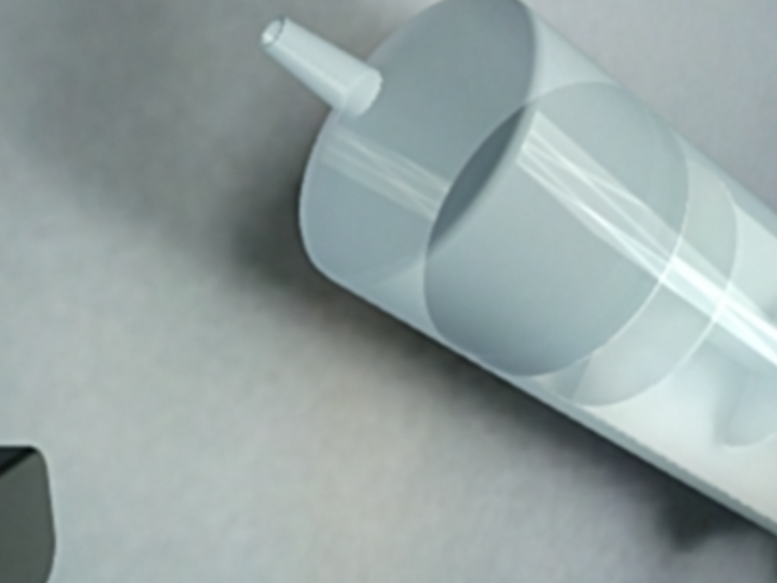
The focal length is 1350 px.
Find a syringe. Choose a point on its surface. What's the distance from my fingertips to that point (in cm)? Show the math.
Where the fingertips would meet: pixel (587, 509), depth ≈ 10.9 cm
Syringe: pixel (478, 106), depth ≈ 24.8 cm
Forward = object depth - fingertip depth = 24.8 - 10.9 = 13.9 cm
Right of the fingertips ≈ -1.7 cm
Down from the fingertips ≈ -4.5 cm
Distance = sqrt(forward^2 + right^2 + down^2) = sqrt(13.9^2 + (-1.7)^2 + (-4.5)^2) = 14.7 cm
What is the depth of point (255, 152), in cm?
28.8
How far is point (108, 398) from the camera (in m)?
0.281
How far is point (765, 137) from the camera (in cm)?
37.9
